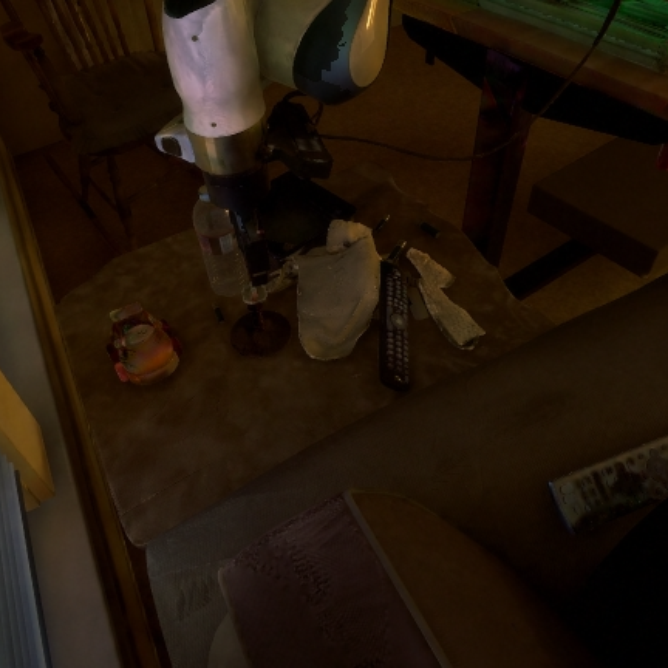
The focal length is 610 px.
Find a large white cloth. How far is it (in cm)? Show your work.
Position in the image: (328, 296)
Edge pixels: (298, 324), (378, 254)
Apparent span = sqrt((378 - 298)^2 + (324 - 254)^2) = 106 px
True span ≈ 15.6 cm
Depth = focal length * true span / apparent span = 610 * 15.6 / 106 = 89.8 cm
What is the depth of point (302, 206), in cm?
109.7
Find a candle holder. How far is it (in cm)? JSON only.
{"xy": [251, 337], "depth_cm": 90.0}
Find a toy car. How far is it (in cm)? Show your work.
Position in the image: (135, 351)
Edge pixels: (109, 358), (171, 329)
Apparent span = sqrt((171 - 109)^2 + (358 - 329)^2) = 68 px
True span ≈ 10.0 cm
Depth = focal length * true span / apparent span = 610 * 10.0 / 68 = 89.7 cm
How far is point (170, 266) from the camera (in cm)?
105.0
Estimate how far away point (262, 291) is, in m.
0.851
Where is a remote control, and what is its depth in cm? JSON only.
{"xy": [665, 456], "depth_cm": 56.3}
